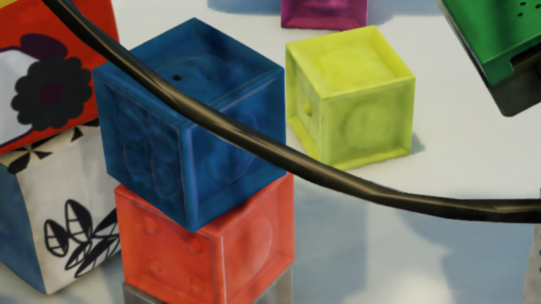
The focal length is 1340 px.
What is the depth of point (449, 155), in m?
0.739
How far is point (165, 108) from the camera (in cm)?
51.1
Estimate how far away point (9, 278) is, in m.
0.667
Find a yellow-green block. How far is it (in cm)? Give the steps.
Pixel: (374, 124)
Edge pixels: (337, 32), (364, 166)
Size in pixels = √((364 − 337)² + (166 − 32)²) = 137 px
Actual size ≈ 7.6 cm
Depth = focal length × actual size / size in pixels = 1340 × 7.6 / 137 = 74.3 cm
